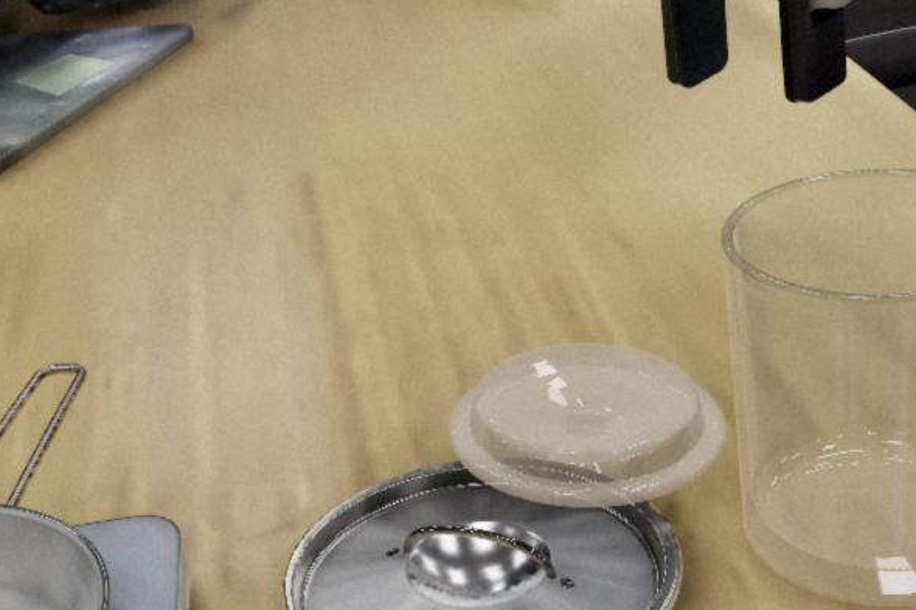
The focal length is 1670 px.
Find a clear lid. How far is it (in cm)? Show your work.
Pixel: (523, 416)
Endpoints: (449, 425), (726, 425)
Size in the image = 726 − 449 = 277 px
Real size ≈ 9.0 cm
Depth = focal length × real size / size in the image = 1670 × 9.0 / 277 = 54.3 cm
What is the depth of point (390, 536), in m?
0.530
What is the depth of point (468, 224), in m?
0.757
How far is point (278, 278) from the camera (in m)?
0.732
